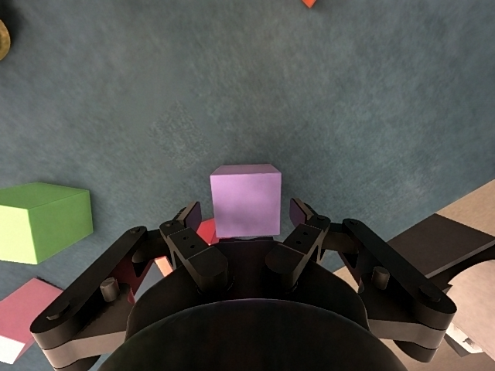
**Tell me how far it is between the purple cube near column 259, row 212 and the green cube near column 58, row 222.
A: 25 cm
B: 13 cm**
A

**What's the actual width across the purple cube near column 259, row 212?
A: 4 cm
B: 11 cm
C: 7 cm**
C

